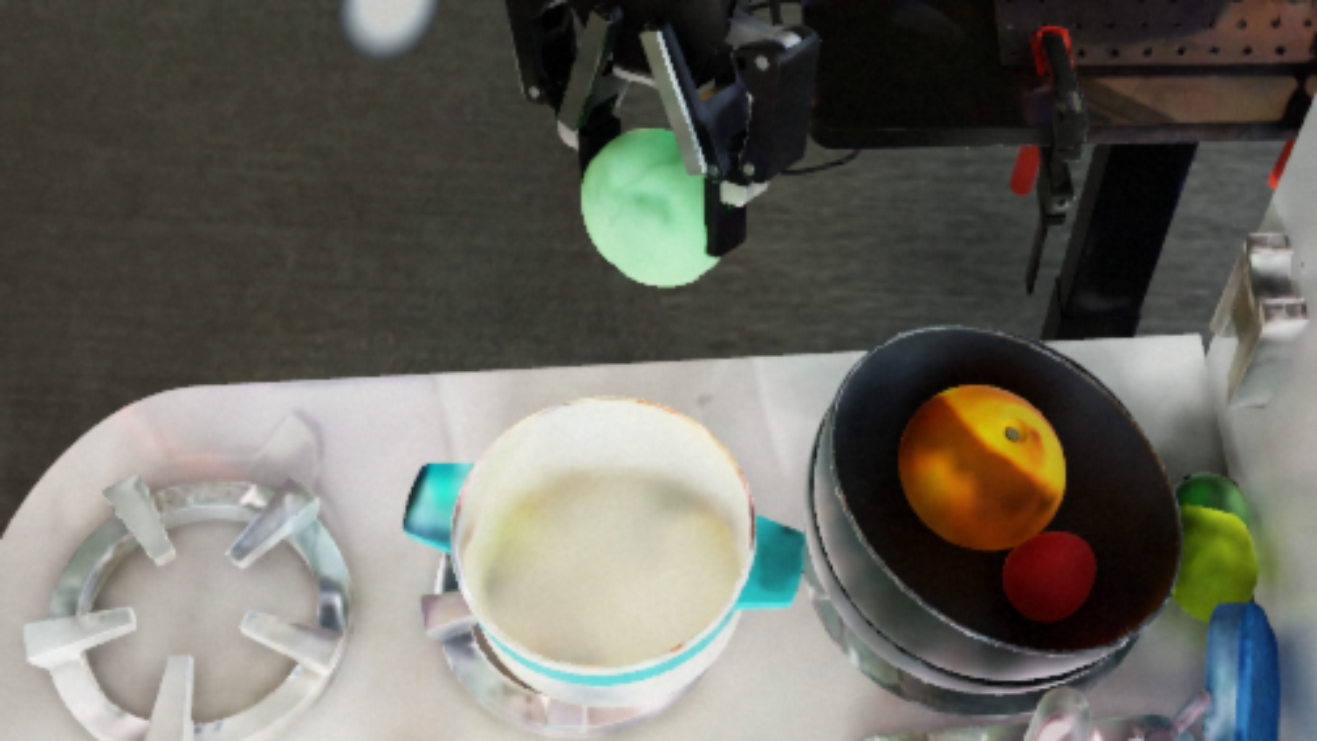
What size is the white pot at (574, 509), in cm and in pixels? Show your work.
True size ≈ 13.2 cm
Edge pixels: (518, 421), (705, 667)
Apparent size = √((705 - 518)² + (667 - 421)²) = 309 px
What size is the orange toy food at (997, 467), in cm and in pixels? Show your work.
True size ≈ 7.5 cm
Edge pixels: (898, 467), (1065, 467)
Apparent size = 1065 - 898 = 167 px
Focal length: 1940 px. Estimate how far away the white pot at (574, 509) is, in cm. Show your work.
Depth = focal length × true size / apparent size = 1940 × 13.2 / 309 = 82.9 cm
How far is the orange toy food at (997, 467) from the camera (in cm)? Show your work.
Depth = focal length × true size / apparent size = 1940 × 7.5 / 167 = 87.1 cm
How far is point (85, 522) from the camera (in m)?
0.888
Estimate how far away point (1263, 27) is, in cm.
147.8
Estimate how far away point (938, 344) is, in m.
0.884
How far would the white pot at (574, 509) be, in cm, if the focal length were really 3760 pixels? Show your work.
Depth = focal length × true size / apparent size = 3760 × 13.2 / 309 = 160.6 cm
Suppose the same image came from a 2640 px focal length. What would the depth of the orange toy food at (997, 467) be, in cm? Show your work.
Depth = focal length × true size / apparent size = 2640 × 7.5 / 167 = 118.6 cm
